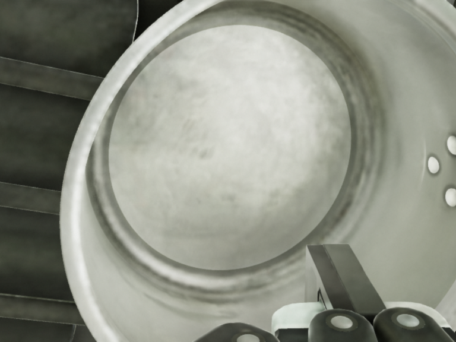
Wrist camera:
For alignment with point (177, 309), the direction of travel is left.
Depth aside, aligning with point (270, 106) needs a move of 0 inches to the left and 1 inch up.
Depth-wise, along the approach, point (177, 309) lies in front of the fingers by 3 inches.
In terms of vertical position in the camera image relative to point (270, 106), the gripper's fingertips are further down.
